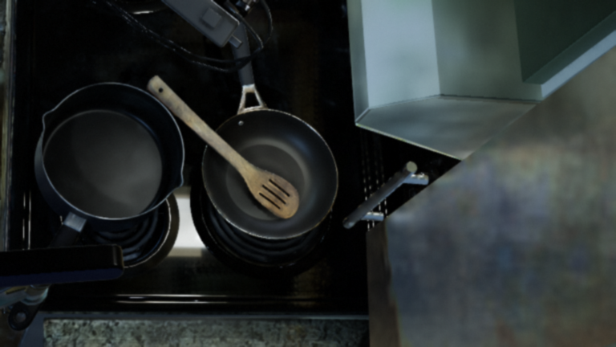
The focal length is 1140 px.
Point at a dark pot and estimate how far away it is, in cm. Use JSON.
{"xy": [101, 156], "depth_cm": 170.3}
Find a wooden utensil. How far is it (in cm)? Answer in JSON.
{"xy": [254, 180], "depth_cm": 174.1}
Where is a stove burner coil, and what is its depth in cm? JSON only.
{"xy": [273, 255], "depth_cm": 174.5}
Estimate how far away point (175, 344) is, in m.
1.727
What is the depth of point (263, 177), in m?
1.749
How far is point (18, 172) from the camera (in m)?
1.670
